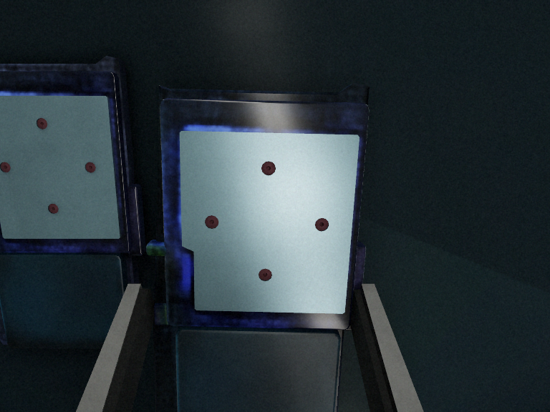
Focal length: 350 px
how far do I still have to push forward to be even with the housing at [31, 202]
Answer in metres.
0.037 metres.

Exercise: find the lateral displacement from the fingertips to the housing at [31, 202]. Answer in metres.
Left 0.086 metres.

